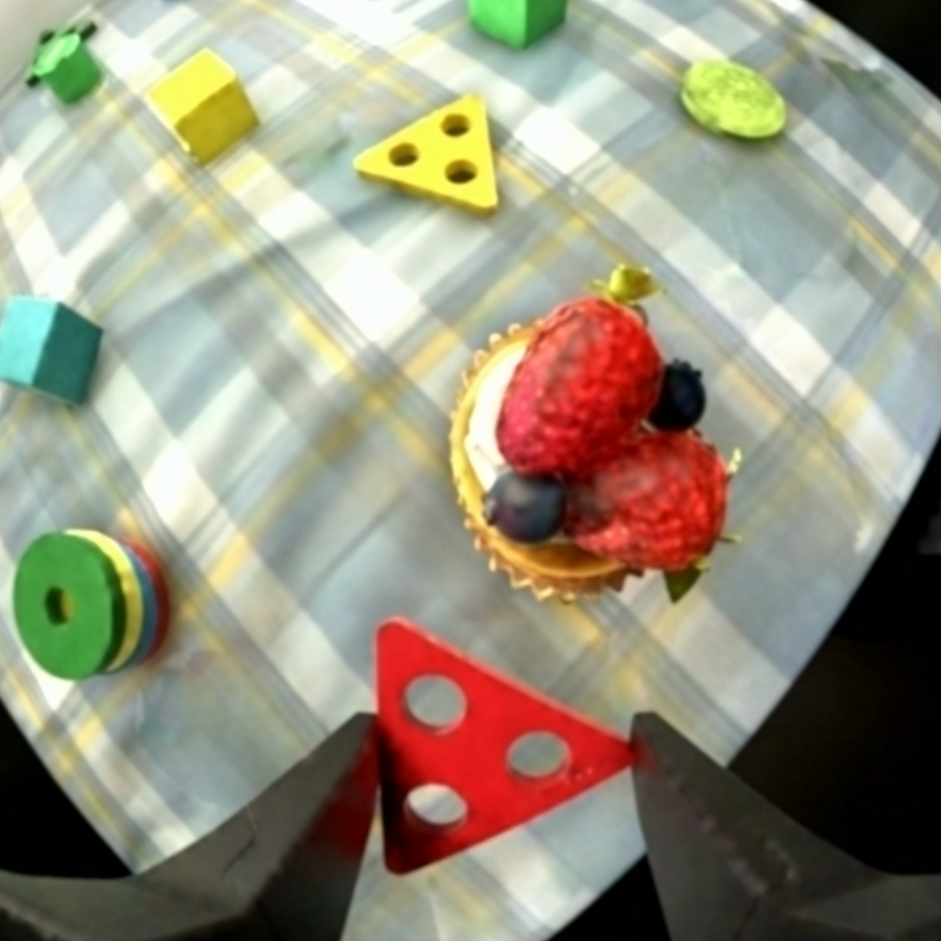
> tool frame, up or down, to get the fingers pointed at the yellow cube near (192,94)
Up
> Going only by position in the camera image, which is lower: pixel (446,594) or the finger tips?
The finger tips
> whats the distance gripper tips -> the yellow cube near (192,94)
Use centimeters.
22.4 cm
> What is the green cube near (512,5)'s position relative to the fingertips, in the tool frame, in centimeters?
Right: 0.5 cm; up: 20.2 cm; forward: 12.7 cm
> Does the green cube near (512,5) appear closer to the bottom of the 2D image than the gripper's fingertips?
No
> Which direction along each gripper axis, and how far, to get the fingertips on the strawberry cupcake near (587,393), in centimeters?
Right: 1.4 cm; up: 6.3 cm; forward: 0.8 cm
